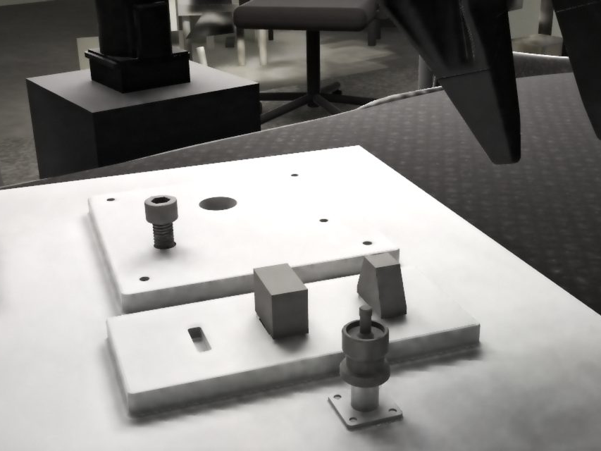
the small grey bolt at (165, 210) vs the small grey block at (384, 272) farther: the small grey bolt
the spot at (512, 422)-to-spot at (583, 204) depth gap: 0.176 meters
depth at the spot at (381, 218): 0.397 meters
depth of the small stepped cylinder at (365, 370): 0.247 meters
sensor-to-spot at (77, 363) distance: 0.285 meters
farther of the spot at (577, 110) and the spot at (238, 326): the spot at (577, 110)
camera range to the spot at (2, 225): 0.398 meters
